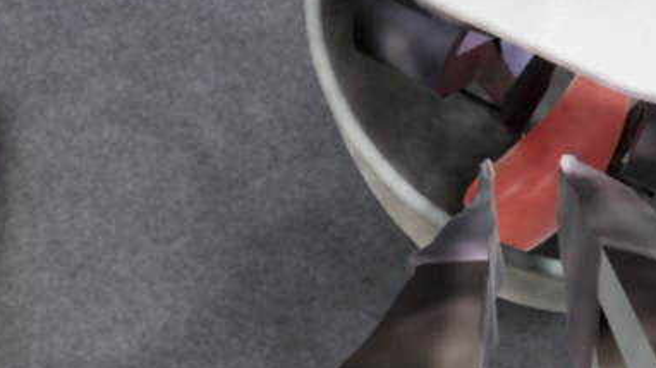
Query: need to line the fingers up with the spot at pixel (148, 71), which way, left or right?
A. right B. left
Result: B.
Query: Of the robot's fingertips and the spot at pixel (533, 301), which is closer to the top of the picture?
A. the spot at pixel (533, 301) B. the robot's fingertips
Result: B.
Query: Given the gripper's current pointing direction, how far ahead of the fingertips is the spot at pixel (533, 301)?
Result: 2.2 centimetres
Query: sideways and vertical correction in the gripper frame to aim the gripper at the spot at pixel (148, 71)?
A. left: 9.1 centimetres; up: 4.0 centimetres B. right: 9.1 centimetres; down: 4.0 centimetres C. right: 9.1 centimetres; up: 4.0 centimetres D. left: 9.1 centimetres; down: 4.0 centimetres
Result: D.
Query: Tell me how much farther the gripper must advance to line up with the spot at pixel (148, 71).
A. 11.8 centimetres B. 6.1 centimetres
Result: A.
